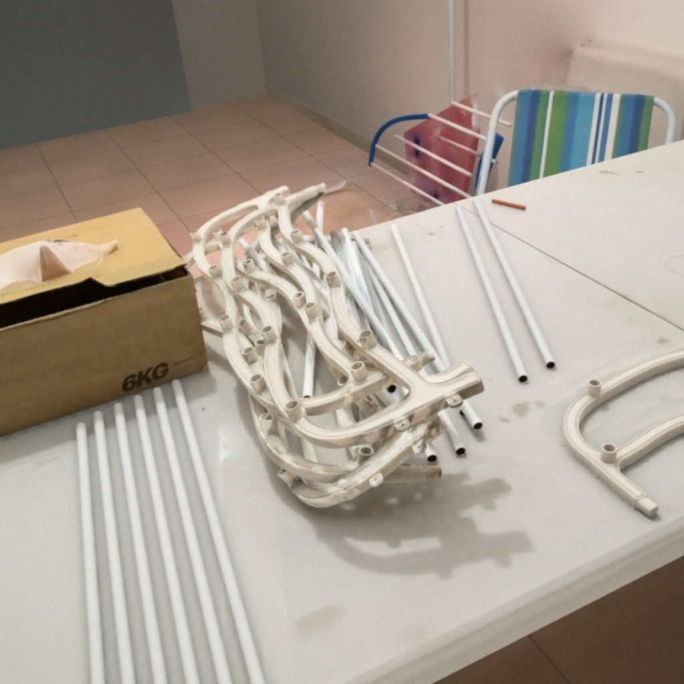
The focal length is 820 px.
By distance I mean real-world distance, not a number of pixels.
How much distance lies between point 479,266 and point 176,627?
2.218 ft

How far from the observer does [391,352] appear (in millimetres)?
950

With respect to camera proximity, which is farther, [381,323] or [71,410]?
[381,323]

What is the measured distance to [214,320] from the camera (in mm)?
998

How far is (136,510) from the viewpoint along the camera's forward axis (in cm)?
77.9

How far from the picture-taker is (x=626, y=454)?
2.578ft

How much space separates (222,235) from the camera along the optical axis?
43.76 inches

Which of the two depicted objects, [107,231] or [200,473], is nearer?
[200,473]

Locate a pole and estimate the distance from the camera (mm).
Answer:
(201,579), 698 mm

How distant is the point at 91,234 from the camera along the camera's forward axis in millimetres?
1021

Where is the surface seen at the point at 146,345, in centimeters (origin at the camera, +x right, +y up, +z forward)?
(-22.3, -0.3, 93.8)

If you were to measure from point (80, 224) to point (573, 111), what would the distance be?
4.176 ft

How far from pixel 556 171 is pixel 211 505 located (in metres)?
1.426

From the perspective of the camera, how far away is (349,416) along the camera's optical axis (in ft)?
2.720

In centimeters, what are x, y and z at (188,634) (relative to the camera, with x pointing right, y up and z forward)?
(-12.2, -23.2, 65.2)

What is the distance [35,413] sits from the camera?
3.011 feet

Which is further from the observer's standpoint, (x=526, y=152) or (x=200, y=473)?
(x=526, y=152)

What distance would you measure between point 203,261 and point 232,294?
136 millimetres

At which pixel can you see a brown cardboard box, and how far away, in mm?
(79, 343), 897 mm
